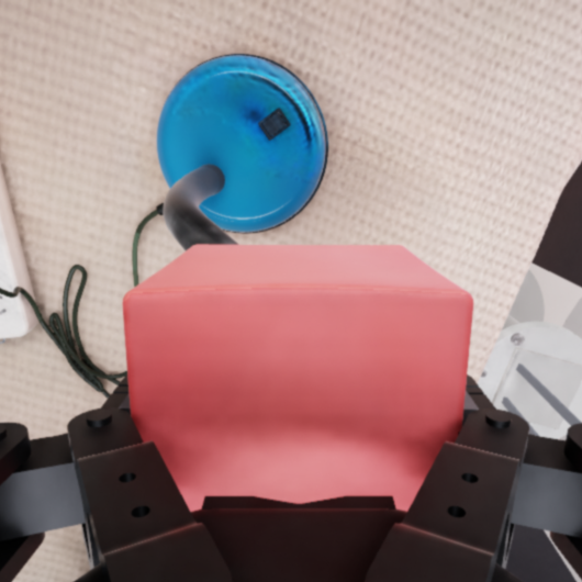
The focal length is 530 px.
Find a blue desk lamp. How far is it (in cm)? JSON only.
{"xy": [235, 109], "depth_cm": 42.5}
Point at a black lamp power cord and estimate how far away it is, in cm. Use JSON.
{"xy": [73, 355], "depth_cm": 49.6}
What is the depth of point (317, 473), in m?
0.116
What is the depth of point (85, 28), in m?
0.430
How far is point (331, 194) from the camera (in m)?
0.473
